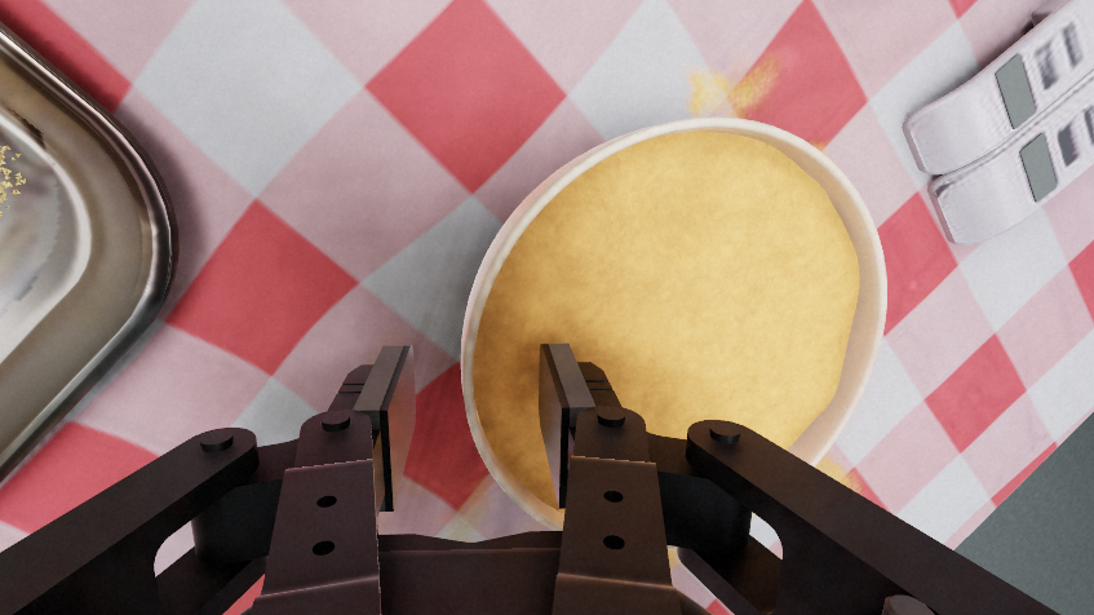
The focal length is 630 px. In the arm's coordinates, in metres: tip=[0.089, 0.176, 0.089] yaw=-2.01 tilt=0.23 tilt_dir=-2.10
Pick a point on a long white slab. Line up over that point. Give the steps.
Long white slab: at (1081, 110)
Going straight down, the gripper lands at: (471, 380)
Error right in the image ≈ 0.232 m
Error up in the image ≈ 0.061 m
Image right, in the arm's axes = (cos(yaw), sin(yaw)) = (cos(-2.01), sin(-2.01)) = (-0.425, -0.905)
Image up, in the arm's axes = (-sin(yaw), cos(yaw)) = (0.905, -0.425)
Move = error right · image right + error up · image up = 0.232 · (-0.425, -0.905) + 0.061 · (0.905, -0.425) = (-0.043, -0.236) m
Target = tip + move = (0.089, 0.176) + (-0.043, -0.236) = (0.046, -0.060) m
Distance to move = √((-0.043)² + (-0.236)²) = 0.240 m
Lined up before the move (within 0.02 m)? 0.240 ≥ 0.02, so no
